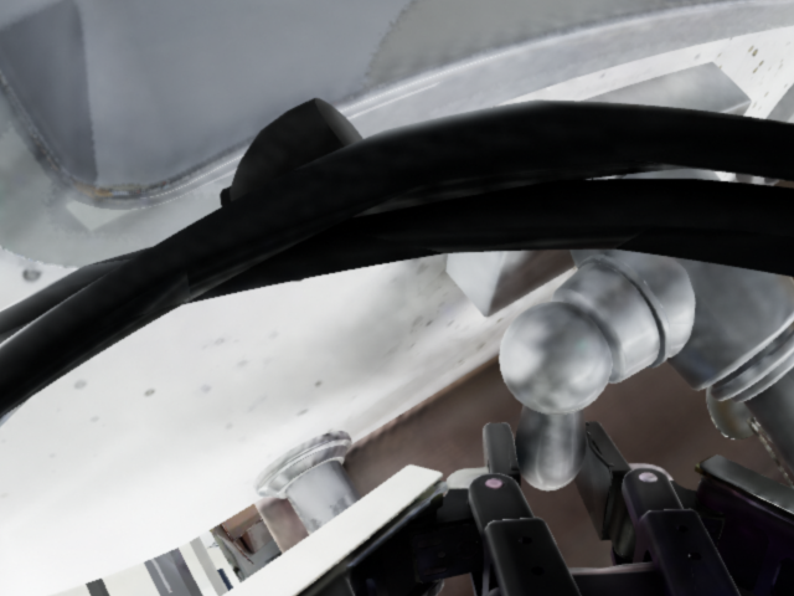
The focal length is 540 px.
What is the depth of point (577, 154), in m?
0.03
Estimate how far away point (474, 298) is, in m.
0.14
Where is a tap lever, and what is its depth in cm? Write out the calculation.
Pixel: (555, 384)
Edge pixels: (506, 331), (599, 395)
Size in pixels = √((599 - 506)² + (395 - 331)²) = 113 px
Actual size ≈ 2.4 cm
Distance from the camera = focal length · actual size / size in pixels = 540 · 2.4 / 113 = 11.5 cm
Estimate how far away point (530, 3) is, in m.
0.09
